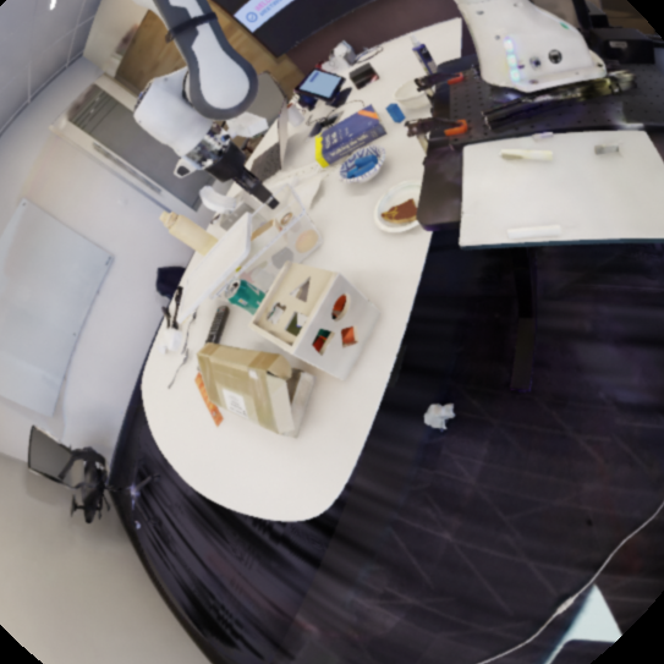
what is distance of the laptop at <261, 165> to the camera
Around 123.9 centimetres.
At what distance from the camera does the white flat panel at <625, 174> appear?
Around 20.6 centimetres.
Give me the difference in range between pixel <283, 630> and the cardboard box at <262, 391>, the first being farther.
Around 48.9 centimetres.
